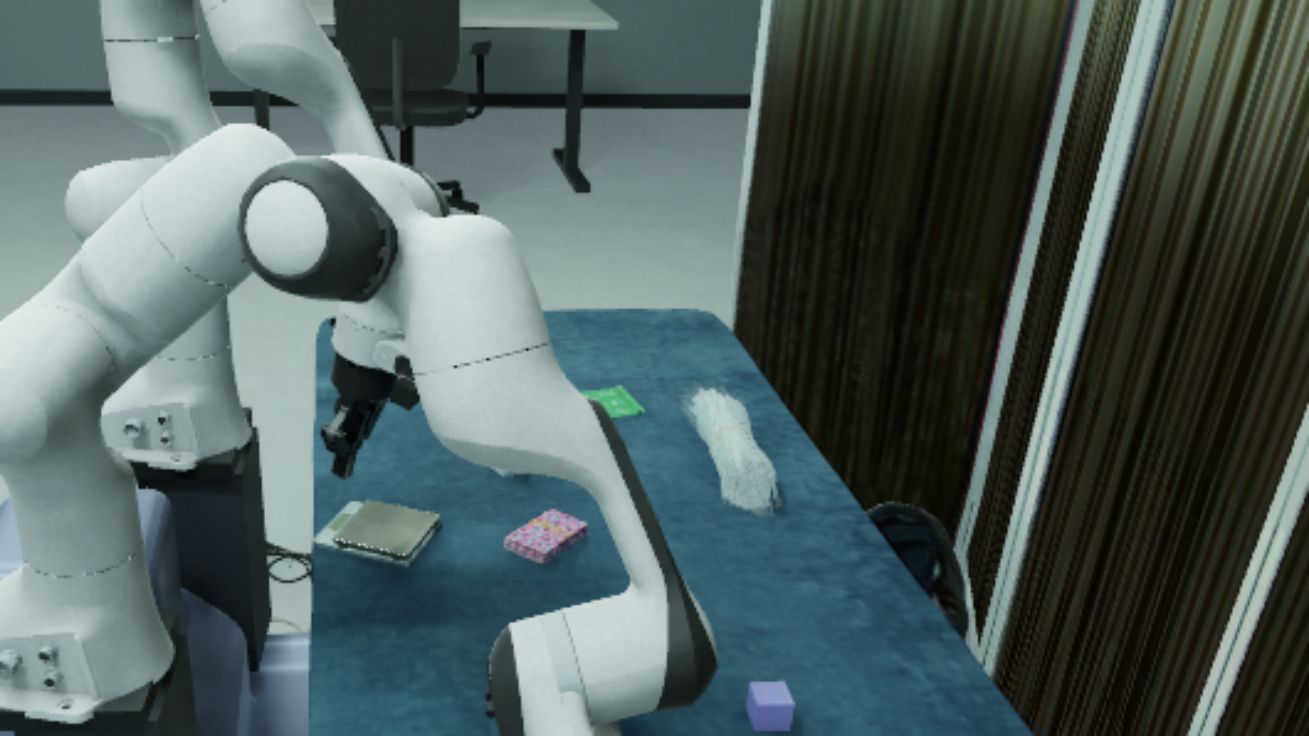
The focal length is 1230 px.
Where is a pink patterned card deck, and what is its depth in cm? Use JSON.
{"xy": [539, 544], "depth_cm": 148.6}
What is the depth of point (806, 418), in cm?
240.8
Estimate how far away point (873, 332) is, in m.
2.305
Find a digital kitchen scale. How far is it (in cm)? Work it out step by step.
Pixel: (401, 539)
Endpoints: (331, 521), (429, 542)
Span in pixels = sqrt((429 - 331)^2 + (542 - 521)^2) = 100 px
Real span ≈ 12.9 cm
Distance from the camera = focal length * real span / span in pixels = 1230 * 12.9 / 100 = 158.7 cm
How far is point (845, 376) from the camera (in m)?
2.354
